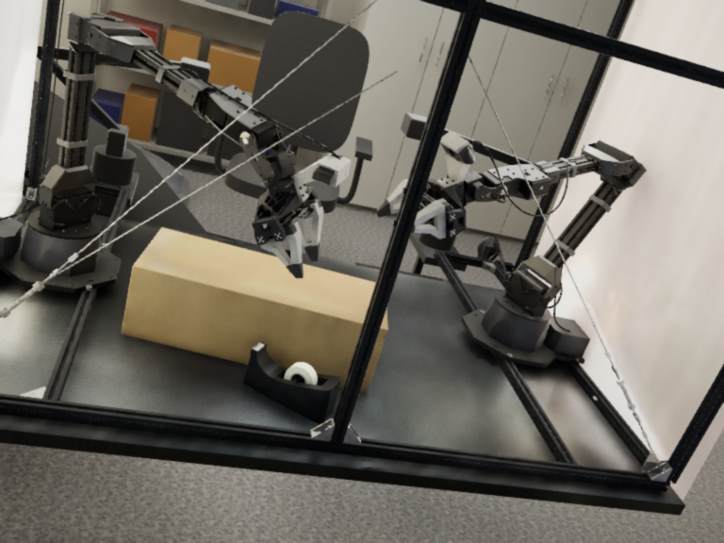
Measured from the camera, the black tape dispenser located at (x=288, y=393) is 1.17 meters away.
From the lens, the white tape roll located at (x=295, y=371) is about 1.18 meters away.
Of the spot at pixel (x=84, y=139) and the spot at pixel (x=617, y=536), the one sitting further away is the spot at pixel (x=617, y=536).
Along the camera's viewing axis, the spot at pixel (x=340, y=327) is 1.23 meters out.
When the spot at pixel (x=26, y=396) and the spot at pixel (x=554, y=377) are compared by camera distance, the farther is the spot at pixel (x=554, y=377).
